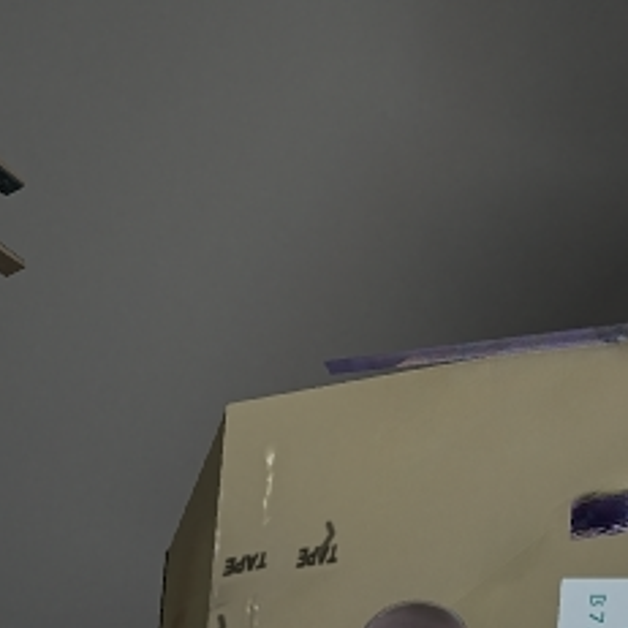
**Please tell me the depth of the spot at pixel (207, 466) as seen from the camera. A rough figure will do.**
Somewhere near 4.5 metres.

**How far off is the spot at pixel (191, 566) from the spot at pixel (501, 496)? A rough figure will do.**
roughly 0.3 metres

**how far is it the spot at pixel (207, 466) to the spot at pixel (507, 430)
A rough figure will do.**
Roughly 0.3 metres in a straight line.

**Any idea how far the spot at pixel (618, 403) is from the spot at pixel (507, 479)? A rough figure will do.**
Approximately 0.1 metres.

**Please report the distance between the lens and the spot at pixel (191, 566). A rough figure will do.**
The depth is 4.5 metres.

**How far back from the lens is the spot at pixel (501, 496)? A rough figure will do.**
Its depth is about 4.3 metres.

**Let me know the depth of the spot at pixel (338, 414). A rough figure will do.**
Around 4.4 metres.

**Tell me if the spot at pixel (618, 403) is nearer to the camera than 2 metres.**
no

